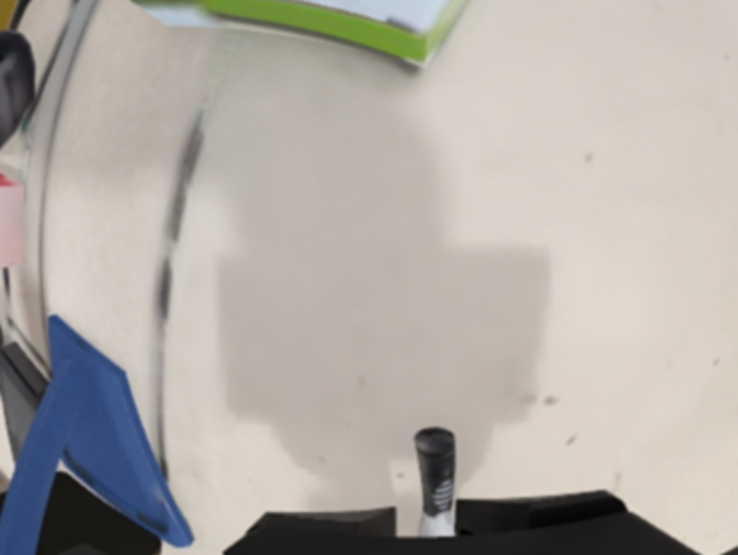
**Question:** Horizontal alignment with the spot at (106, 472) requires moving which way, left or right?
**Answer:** left

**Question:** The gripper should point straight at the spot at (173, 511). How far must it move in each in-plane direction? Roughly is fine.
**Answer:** left by 0.12 m, down by 0.02 m

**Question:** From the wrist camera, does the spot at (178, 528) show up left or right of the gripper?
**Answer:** left

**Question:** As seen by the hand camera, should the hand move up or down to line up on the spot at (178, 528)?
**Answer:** down

